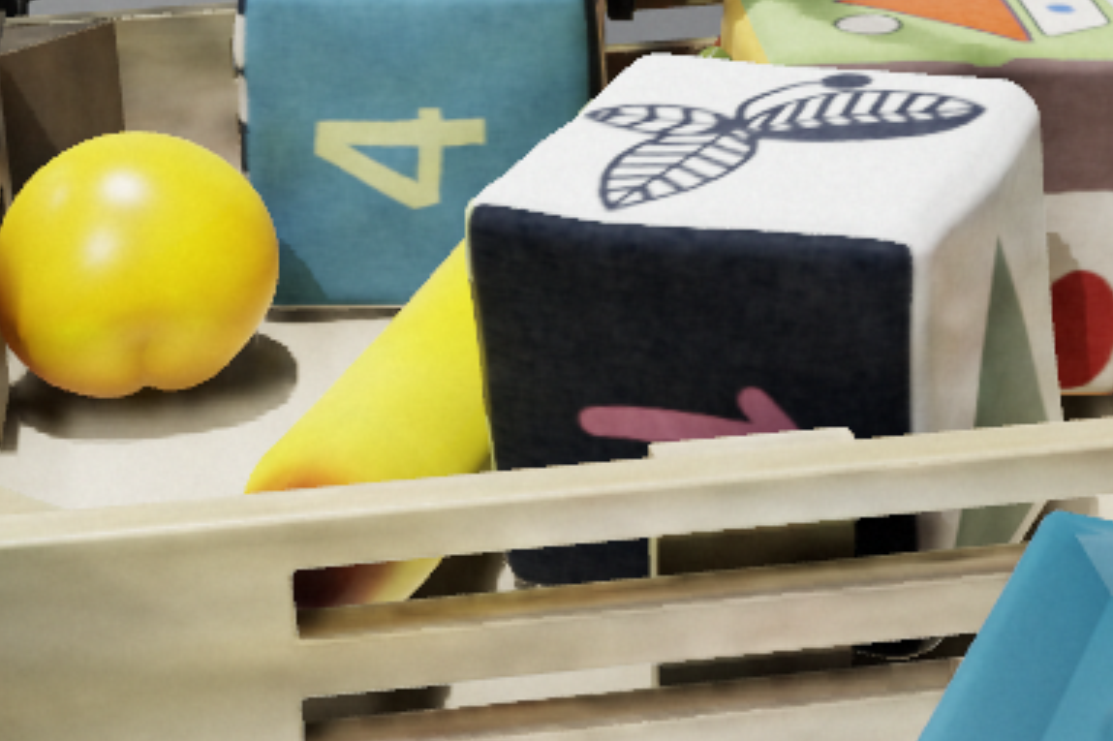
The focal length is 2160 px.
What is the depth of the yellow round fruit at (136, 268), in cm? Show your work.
True size: about 5.4 cm
Endpoints: (136, 131), (136, 388)
Size in pixels = 388 - 131 = 257 px
Depth = focal length * true size / size in pixels = 2160 * 5.4 / 257 = 45.4 cm
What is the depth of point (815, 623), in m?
0.323
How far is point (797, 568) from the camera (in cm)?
32.8
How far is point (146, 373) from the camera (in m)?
0.450
